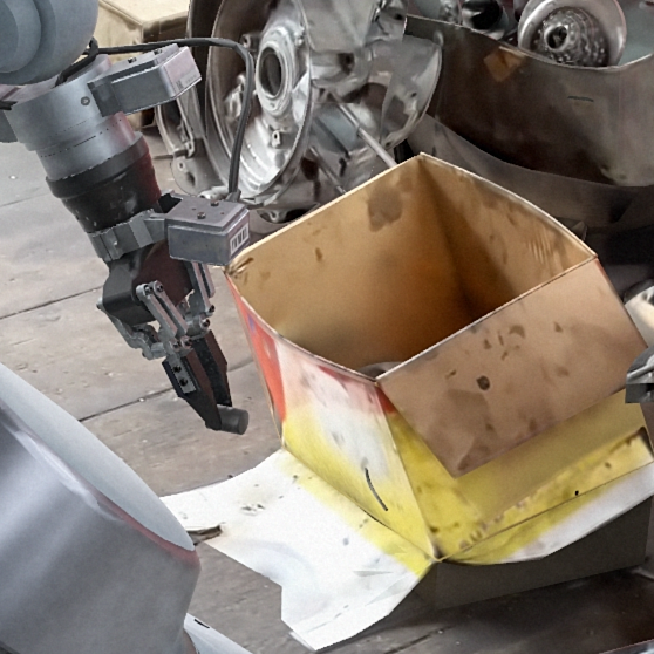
What's the range from the camera to the small metal cylinder at (240, 422)? (Unit: m)
1.64 meters
i need the depth for the open cardboard box at (495, 320)
(Unit: m)
1.68 meters
please estimate depth for point (259, 340)
(Unit: m)
1.83 meters
How far is the open cardboard box at (495, 320) away from point (259, 340)? (Unit: m)
0.22 meters
Work out how far point (358, 120) is from the camera's viewpoint. (Unit: m)
2.08 meters
